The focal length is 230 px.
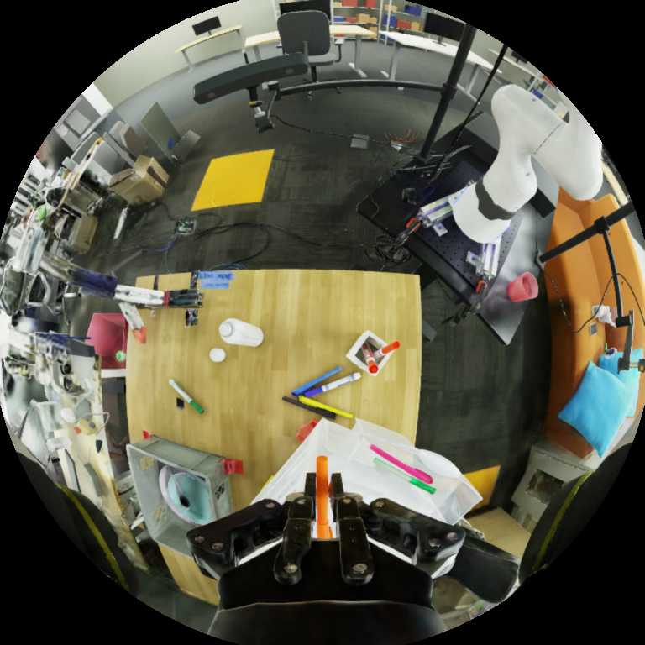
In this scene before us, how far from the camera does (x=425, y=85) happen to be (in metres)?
0.301

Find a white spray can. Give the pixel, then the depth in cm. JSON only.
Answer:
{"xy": [233, 334], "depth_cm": 39.8}

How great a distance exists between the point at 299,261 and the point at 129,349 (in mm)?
1055

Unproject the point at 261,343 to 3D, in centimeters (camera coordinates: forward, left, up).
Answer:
(55.1, 15.0, -5.1)

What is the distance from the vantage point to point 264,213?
4.721 feet

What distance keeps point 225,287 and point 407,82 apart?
0.721 m

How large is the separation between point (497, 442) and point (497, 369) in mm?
541

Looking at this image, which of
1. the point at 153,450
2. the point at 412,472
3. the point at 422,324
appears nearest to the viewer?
the point at 412,472

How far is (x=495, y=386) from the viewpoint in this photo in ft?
3.948

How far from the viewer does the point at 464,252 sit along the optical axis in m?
0.532

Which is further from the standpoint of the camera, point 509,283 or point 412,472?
point 509,283

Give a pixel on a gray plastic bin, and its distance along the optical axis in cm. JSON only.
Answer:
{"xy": [147, 494], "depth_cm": 42.0}

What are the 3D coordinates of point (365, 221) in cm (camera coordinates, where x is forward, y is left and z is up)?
(139.5, -28.5, 66.8)

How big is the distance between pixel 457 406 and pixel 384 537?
1439mm

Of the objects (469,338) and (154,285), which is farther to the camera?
(469,338)

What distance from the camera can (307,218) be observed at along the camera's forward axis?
1.416 meters

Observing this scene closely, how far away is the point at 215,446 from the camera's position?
51.8 cm

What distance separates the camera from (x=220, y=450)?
1.692ft

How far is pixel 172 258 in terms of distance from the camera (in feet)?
4.708

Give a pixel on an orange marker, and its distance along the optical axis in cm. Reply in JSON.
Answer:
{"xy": [321, 466], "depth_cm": 13.9}
